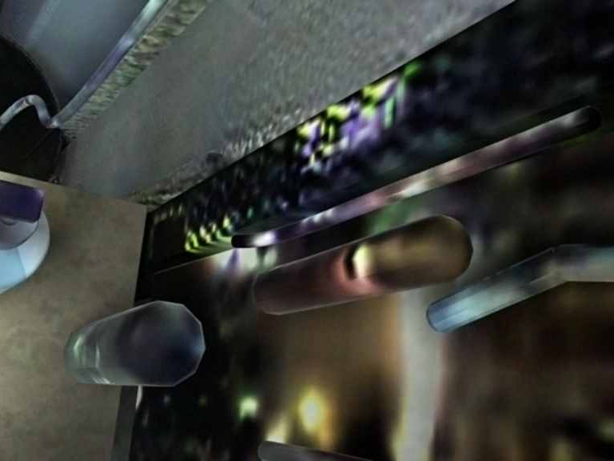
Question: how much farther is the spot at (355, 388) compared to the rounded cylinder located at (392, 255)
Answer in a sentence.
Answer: How much farther the spot at (355, 388) is than the rounded cylinder located at (392, 255) from the camera: 5.9 cm.

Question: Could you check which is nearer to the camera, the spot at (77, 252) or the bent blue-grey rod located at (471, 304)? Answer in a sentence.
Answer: Between the bent blue-grey rod located at (471, 304) and the spot at (77, 252), the nearer to the camera turns out to be the bent blue-grey rod located at (471, 304).

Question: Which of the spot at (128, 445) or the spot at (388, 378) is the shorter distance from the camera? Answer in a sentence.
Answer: Out of the spot at (128, 445) and the spot at (388, 378), closest to the camera is the spot at (388, 378).

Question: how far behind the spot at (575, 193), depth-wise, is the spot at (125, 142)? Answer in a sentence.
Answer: The spot at (125, 142) is farther from the camera than the spot at (575, 193) by 49.1 cm.

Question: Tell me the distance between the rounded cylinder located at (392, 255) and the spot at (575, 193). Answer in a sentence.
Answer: In the real scene, the rounded cylinder located at (392, 255) and the spot at (575, 193) are separated by 5.2 cm, point to point.

